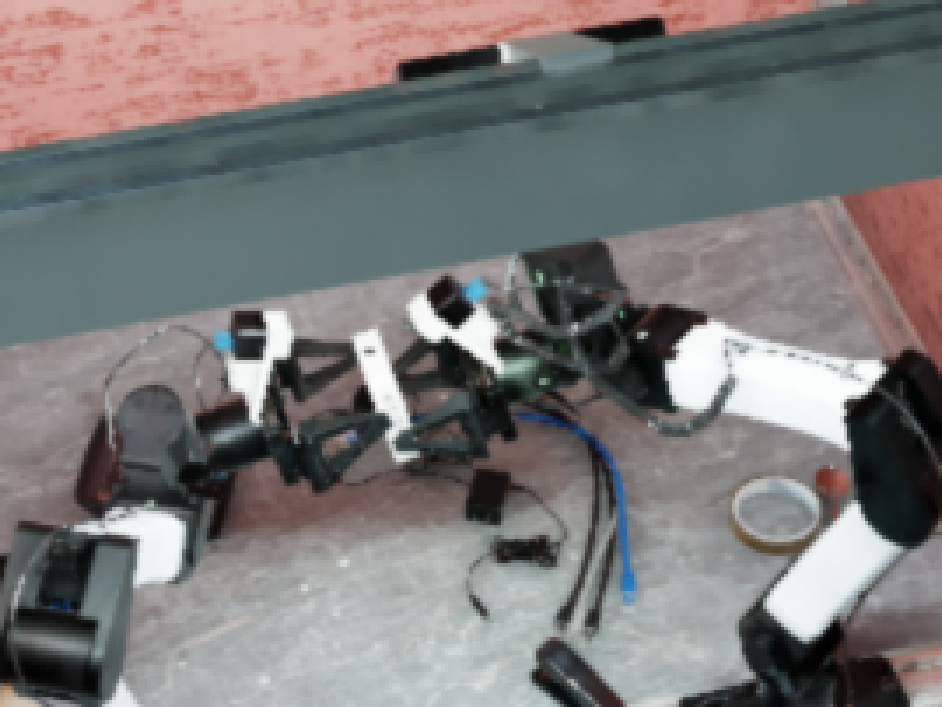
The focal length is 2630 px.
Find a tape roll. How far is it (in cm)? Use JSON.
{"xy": [814, 530], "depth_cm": 249.1}
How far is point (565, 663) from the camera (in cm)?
235.8
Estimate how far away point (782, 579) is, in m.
2.230
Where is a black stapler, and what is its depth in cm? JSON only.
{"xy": [576, 684], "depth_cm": 234.9}
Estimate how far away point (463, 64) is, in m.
1.544
